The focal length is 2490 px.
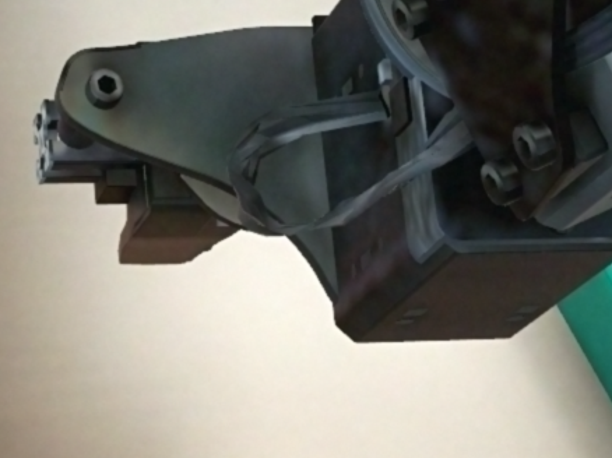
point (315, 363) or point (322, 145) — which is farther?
point (315, 363)

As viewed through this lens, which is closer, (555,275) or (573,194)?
(573,194)

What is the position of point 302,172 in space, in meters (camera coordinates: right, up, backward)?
(0.000, 0.008, -0.349)

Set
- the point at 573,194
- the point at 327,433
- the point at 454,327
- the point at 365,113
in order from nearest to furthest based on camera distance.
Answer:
the point at 573,194 → the point at 365,113 → the point at 454,327 → the point at 327,433

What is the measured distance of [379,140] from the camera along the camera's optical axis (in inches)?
12.84

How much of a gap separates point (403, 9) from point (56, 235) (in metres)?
0.21

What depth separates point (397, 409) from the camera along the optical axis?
503mm

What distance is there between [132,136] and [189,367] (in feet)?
0.51

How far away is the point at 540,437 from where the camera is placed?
0.51 meters

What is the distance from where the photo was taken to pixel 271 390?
49.7 cm

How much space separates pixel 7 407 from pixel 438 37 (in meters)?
0.21

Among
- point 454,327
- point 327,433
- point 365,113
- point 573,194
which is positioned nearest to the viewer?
point 573,194

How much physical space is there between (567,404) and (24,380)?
4.44 inches

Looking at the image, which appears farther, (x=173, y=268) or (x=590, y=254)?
(x=173, y=268)

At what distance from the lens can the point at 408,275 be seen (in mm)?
320

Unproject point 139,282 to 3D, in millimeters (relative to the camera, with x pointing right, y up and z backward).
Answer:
(-33, -11, -496)

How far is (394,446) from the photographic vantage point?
50.0 centimetres

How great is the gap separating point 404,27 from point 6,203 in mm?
211

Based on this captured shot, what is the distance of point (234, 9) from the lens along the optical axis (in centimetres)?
52.0

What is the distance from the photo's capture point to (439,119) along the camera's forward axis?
12.16 inches

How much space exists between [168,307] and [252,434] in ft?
0.10

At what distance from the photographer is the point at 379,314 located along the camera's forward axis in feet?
1.10

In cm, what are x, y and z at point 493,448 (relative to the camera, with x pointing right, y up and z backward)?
(3.8, -4.5, -50.6)
